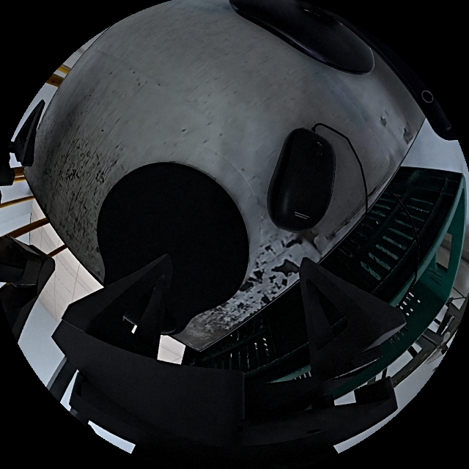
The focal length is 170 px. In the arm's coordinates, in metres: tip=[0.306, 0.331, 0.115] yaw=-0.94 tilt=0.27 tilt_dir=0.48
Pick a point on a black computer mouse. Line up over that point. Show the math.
Black computer mouse: at (295, 195)
Where the gripper would land: (233, 235)
Offset right in the image: about 0.047 m
Offset up in the image: about 0.045 m
Image right, in the arm's axes = (cos(yaw), sin(yaw)) = (cos(-0.94), sin(-0.94)) = (0.590, -0.808)
Image up, in the arm's axes = (-sin(yaw), cos(yaw)) = (0.808, 0.590)
Move = offset right * image right + offset up * image up = 0.047 * (0.590, -0.808) + 0.045 * (0.808, 0.590) = (0.064, -0.011) m
Goal = tip + move = (0.306, 0.331) + (0.064, -0.011) = (0.370, 0.320) m
Distance to move = sqrt(0.064^2 + (-0.011)^2) = 0.065 m
Already lined up (within 0.02 m)? 0.065 >= 0.02, so no
